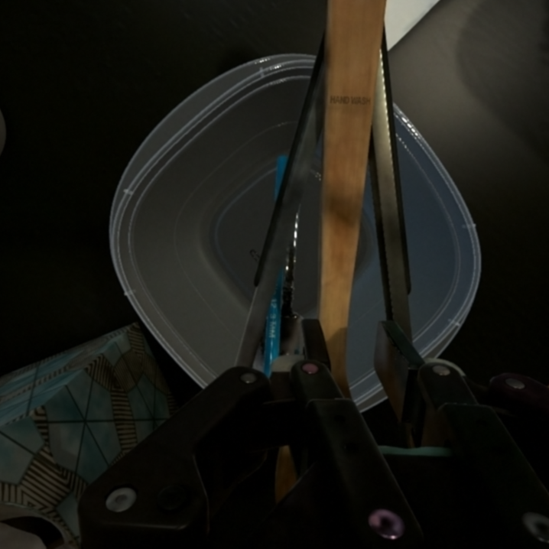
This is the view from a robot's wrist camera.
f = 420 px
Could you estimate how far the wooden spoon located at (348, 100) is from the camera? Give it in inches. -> 6.5 inches
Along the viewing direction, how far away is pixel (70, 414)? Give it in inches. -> 7.4 inches
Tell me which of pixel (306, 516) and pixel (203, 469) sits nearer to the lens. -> pixel (306, 516)
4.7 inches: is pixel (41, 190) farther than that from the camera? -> yes
